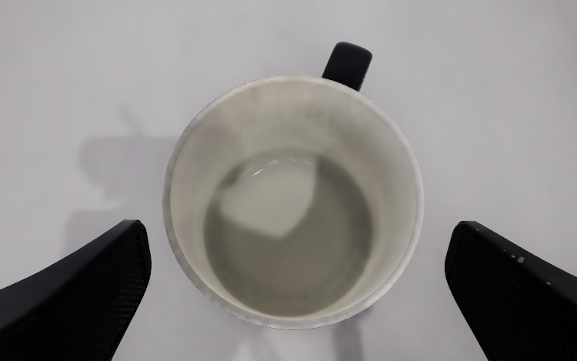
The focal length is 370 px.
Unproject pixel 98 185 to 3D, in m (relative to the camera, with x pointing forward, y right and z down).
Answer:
(0.205, -0.106, 0.003)

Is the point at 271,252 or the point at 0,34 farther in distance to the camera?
the point at 0,34

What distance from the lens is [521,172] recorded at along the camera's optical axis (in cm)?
21.3

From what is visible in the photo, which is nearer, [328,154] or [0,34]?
[328,154]

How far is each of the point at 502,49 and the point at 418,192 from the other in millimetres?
180

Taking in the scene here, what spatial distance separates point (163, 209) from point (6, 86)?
184mm

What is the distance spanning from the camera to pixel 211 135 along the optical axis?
13.8 centimetres

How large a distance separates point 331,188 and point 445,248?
7.0 cm

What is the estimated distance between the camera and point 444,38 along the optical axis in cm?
23.7

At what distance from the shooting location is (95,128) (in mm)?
214

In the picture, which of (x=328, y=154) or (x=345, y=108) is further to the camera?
(x=328, y=154)

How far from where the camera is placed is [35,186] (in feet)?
0.669

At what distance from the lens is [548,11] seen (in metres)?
0.246

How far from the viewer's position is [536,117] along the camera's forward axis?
22.3 cm

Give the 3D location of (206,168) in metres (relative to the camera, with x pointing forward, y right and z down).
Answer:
(0.158, -0.035, -0.005)

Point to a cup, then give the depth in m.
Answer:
(255, 197), 0.199 m

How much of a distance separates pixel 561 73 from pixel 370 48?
122 millimetres

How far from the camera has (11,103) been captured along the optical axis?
21.8 centimetres
